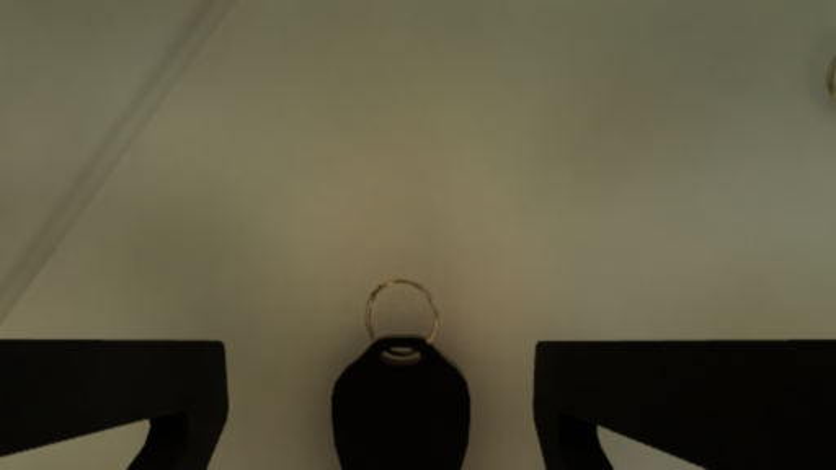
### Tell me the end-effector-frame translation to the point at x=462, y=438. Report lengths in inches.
0.7 in to the right, 1.0 in down and 1.0 in forward to reach the point at x=462, y=438.

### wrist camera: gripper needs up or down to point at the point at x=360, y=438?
Down, in the image.

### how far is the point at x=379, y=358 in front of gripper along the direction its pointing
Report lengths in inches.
About 1.2 in.

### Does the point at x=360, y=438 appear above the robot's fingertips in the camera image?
No.

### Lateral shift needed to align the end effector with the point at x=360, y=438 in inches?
0.3 in to the left to line up with the point at x=360, y=438.

